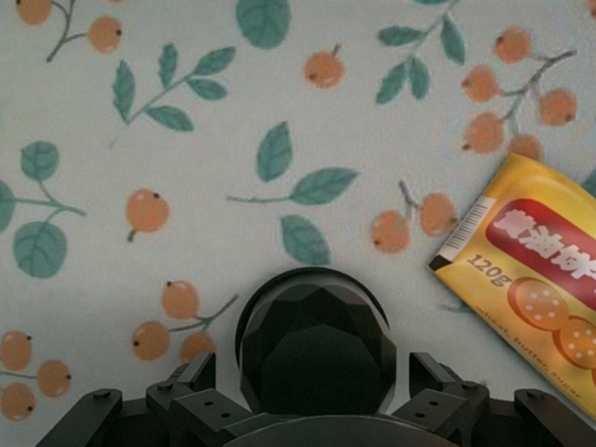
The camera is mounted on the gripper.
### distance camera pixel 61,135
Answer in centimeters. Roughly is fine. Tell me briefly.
23 cm or so.

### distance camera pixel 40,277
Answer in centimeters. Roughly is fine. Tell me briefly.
23 cm or so.

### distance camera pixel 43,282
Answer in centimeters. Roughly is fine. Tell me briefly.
23 cm or so.

